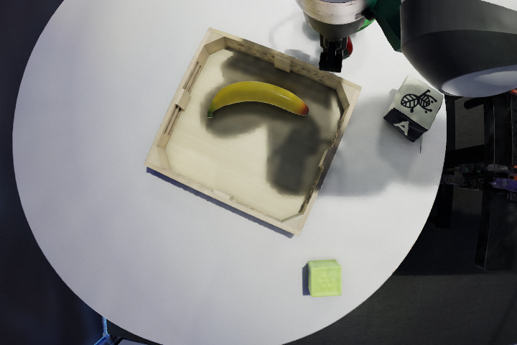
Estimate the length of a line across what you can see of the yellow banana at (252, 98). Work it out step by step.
Real size ≈ 15.5 cm
Edges: (212, 99), (299, 97)
Apparent size = √((299 - 212)² + (99 - 97)²) = 87 px
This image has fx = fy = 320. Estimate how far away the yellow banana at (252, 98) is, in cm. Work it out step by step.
Depth = focal length × real size / apparent size = 320 × 15.5 / 87 = 57.0 cm
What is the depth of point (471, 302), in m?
1.267
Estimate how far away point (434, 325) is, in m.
1.277
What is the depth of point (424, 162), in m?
0.561
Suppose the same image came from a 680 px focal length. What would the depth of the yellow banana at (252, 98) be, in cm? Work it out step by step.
Depth = focal length × real size / apparent size = 680 × 15.5 / 87 = 121.1 cm
